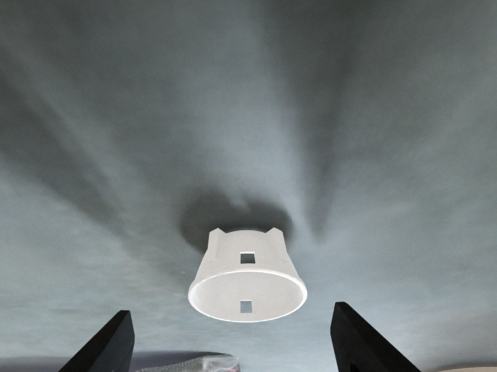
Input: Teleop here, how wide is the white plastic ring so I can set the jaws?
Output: 31 millimetres
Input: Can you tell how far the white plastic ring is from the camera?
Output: 109 millimetres
